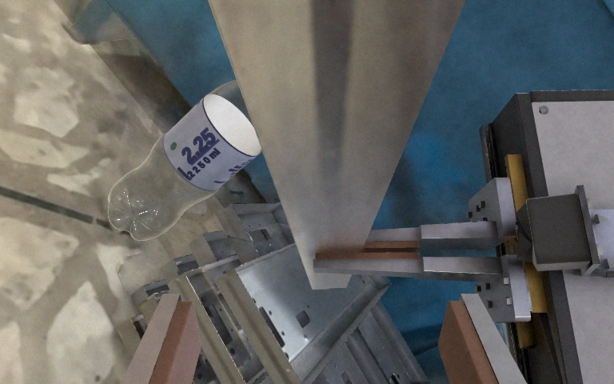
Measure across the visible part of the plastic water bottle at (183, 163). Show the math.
Physical span ~ 10.7 cm
Opposite edges: (160, 136), (211, 195)
Apparent span = sqrt((211 - 160)**2 + (195 - 136)**2) = 78 px
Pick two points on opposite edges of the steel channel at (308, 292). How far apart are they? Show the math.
Physical span ~ 15.1 cm
Opposite edges: (282, 247), (341, 347)
Apparent span = sqrt((341 - 282)**2 + (347 - 247)**2) = 116 px
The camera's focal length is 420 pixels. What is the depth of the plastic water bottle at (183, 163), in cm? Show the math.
Distance from the camera = focal length * physical span / apparent span = 420 * 10.7 / 78 = 57.6 cm
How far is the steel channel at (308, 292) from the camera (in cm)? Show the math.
Distance from the camera = focal length * physical span / apparent span = 420 * 15.1 / 116 = 54.7 cm
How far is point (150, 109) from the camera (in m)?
0.908
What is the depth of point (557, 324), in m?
0.163
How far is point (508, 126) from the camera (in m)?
0.204
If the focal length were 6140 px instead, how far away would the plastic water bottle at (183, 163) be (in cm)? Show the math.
Distance from the camera = focal length * physical span / apparent span = 6140 * 10.7 / 78 = 842.3 cm
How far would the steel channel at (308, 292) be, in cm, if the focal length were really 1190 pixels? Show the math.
Distance from the camera = focal length * physical span / apparent span = 1190 * 15.1 / 116 = 154.9 cm
